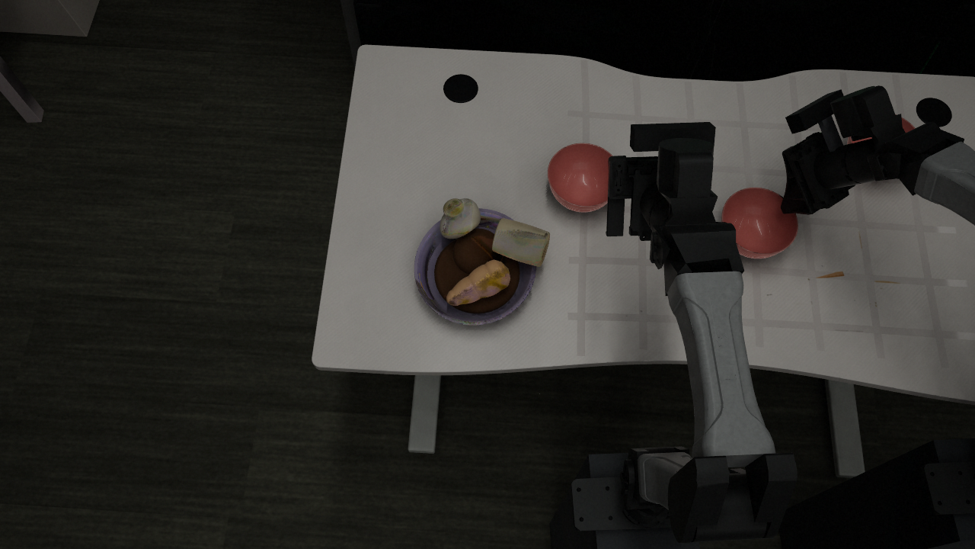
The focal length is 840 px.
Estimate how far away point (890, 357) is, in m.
1.256
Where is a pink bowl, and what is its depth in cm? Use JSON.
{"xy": [583, 189], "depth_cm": 136.6}
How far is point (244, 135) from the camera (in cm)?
223.2
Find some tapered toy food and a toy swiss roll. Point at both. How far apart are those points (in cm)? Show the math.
Tapered toy food: pixel (491, 279), depth ≈ 122.7 cm
Toy swiss roll: pixel (505, 239), depth ≈ 124.0 cm
Difference in the image plane ≈ 6.3 cm
Depth difference = 124.0 − 122.7 = 1.3 cm
Straight-line distance = √(difference in the image plane² + depth difference²) = √(6.3² + 1.3²) = 6.4 cm
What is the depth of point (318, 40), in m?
2.367
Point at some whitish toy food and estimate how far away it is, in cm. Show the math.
Pixel: (464, 212)
Edge pixels: (441, 218), (480, 218)
Span in pixels = 480 − 441 = 39 px
Physical span ≈ 6.0 cm
Depth = focal length × physical span / span in pixels = 840 × 6.0 / 39 = 129.2 cm
